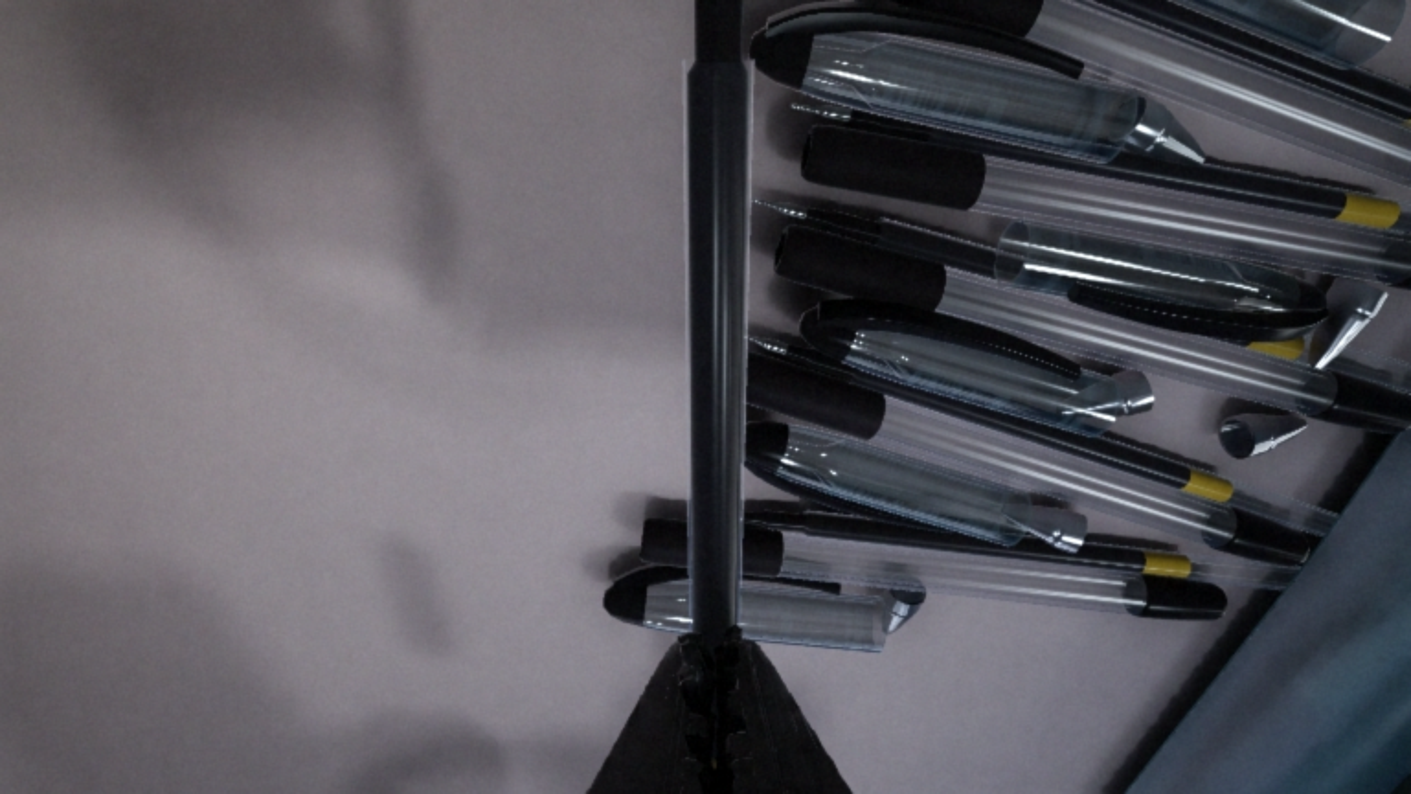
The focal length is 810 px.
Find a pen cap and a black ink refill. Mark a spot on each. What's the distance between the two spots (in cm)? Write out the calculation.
Pen cap: at (840, 50), depth ≈ 12.1 cm
Black ink refill: at (715, 285), depth ≈ 6.9 cm
Difference in the image plane ≈ 4.6 cm
Depth difference = 12.1 - 6.9 = 5.2 cm
Distance = √(difference in the image plane² + depth difference²) = √(4.6² + 5.2²) = 6.9 cm
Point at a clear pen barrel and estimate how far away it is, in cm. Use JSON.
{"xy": [1116, 34], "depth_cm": 12.1}
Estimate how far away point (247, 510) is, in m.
0.170
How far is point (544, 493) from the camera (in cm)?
16.9
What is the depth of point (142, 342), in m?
0.153
